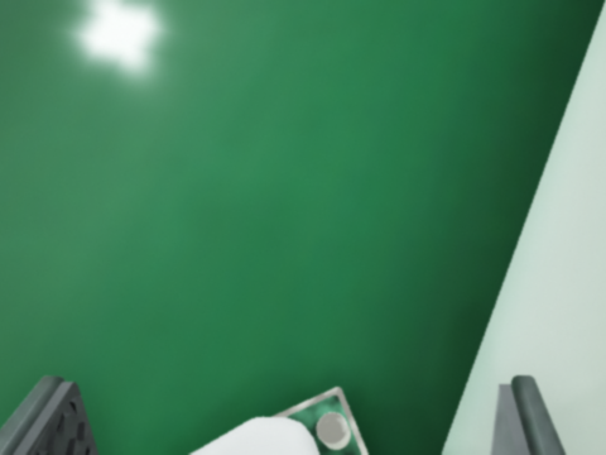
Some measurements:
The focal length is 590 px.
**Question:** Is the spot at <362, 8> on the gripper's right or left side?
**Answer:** right

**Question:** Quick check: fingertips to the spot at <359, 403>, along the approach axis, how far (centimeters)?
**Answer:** 2 centimeters

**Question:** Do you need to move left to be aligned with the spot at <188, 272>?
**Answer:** yes

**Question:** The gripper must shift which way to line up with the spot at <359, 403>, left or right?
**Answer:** right

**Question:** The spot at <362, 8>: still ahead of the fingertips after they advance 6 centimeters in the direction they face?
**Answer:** yes

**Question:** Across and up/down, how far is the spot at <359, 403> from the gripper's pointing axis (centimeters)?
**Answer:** right by 1 centimeter, down by 1 centimeter

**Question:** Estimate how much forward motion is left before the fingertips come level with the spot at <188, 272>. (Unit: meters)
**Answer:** 0.04 meters

